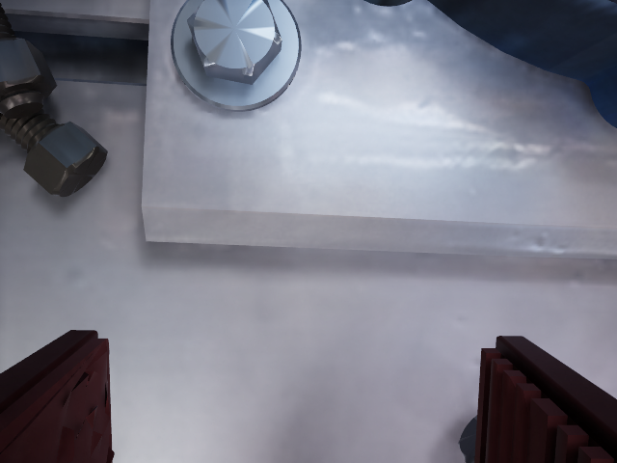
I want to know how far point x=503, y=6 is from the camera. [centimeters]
11.9 cm.
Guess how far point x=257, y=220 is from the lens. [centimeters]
13.6 cm.
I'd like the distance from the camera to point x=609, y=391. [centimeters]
17.2 cm.
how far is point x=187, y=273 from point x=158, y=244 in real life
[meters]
0.012 m.
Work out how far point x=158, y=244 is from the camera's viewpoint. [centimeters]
15.9 cm.
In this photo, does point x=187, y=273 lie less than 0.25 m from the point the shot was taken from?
Yes.
